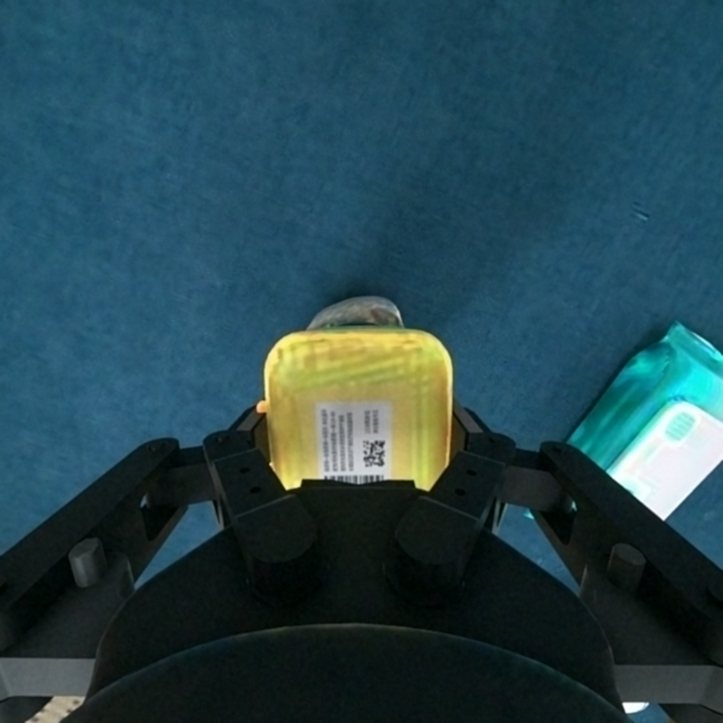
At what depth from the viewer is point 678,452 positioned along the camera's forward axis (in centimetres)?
25.2

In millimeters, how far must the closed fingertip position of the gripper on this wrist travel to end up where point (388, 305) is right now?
101

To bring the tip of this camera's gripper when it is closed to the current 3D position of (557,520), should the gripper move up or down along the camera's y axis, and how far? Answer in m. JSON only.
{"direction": "down", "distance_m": 0.024}

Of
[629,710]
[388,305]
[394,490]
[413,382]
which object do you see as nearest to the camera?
[394,490]

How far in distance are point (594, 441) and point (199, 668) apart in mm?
328

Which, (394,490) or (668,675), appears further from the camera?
(394,490)

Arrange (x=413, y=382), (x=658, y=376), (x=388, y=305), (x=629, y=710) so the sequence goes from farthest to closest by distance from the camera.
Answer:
(x=629, y=710) → (x=658, y=376) → (x=388, y=305) → (x=413, y=382)

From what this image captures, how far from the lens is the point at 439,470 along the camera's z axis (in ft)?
0.40

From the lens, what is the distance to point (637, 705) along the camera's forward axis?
12.15 inches

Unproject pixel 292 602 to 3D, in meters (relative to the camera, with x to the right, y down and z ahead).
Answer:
(-0.012, 0.040, 0.053)

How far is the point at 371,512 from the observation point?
0.07 metres

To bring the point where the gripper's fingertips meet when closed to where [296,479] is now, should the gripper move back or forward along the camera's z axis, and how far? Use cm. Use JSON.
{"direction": "back", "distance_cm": 2.9}

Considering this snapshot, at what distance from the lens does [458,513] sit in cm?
6.3

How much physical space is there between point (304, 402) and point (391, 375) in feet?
0.11

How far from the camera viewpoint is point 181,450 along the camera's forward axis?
0.11 m

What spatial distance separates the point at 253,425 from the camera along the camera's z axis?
0.12 meters

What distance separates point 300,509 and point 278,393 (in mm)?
57

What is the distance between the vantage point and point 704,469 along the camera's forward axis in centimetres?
25.6

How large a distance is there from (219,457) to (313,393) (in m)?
0.04

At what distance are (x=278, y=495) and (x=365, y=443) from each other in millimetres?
53

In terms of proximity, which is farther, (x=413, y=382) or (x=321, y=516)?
(x=413, y=382)

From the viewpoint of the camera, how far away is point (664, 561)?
61mm

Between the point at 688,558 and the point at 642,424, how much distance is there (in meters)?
0.25

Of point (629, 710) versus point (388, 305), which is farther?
point (629, 710)

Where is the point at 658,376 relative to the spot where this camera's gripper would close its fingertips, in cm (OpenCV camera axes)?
(23.4, -1.3, 9.6)

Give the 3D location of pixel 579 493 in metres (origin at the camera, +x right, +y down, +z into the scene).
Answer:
(0.056, 0.034, 0.082)

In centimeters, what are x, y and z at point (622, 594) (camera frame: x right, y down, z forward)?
(5.1, 4.6, 6.2)
